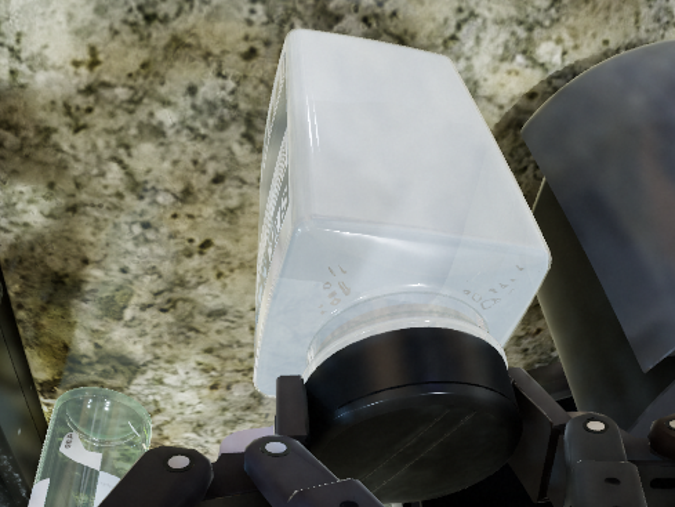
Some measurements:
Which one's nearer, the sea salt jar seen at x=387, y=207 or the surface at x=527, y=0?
The sea salt jar seen at x=387, y=207
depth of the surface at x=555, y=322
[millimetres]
About 299 millimetres
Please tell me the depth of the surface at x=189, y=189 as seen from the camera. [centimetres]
About 31.4 centimetres
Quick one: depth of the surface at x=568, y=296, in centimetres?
About 28.1 centimetres
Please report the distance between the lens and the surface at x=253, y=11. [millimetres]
About 256 millimetres
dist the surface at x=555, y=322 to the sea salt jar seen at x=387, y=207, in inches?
About 7.0 inches
